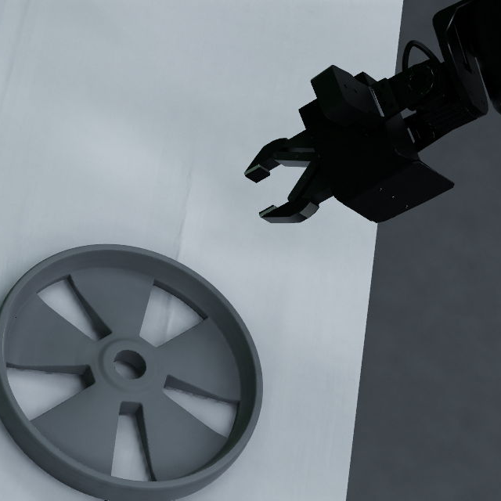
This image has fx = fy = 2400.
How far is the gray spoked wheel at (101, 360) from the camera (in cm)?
245.1
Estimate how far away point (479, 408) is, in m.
3.537
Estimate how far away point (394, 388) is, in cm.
350.8
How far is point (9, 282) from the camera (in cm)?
251.9
